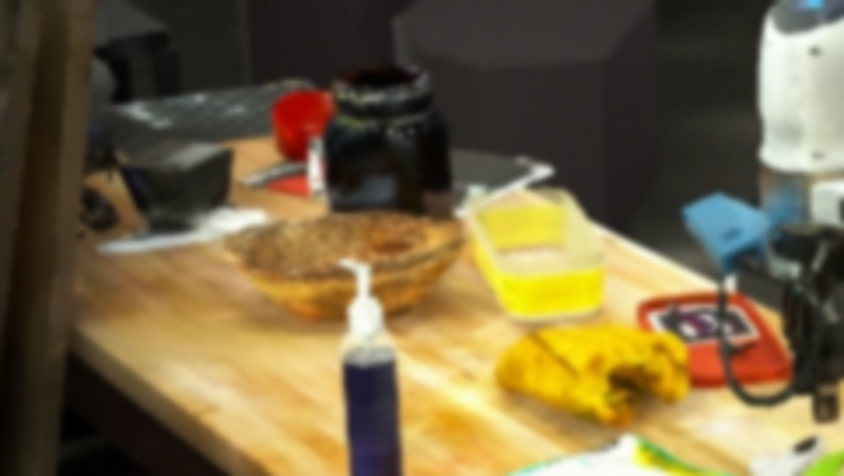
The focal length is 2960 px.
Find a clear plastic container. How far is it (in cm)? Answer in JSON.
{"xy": [530, 274], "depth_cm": 295.1}
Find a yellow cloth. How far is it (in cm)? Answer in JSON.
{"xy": [565, 376], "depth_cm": 269.4}
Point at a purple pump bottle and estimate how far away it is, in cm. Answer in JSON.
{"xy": [383, 428], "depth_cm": 253.7}
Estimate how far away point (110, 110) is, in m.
3.716
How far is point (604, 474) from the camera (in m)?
2.518
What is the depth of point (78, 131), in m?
2.942
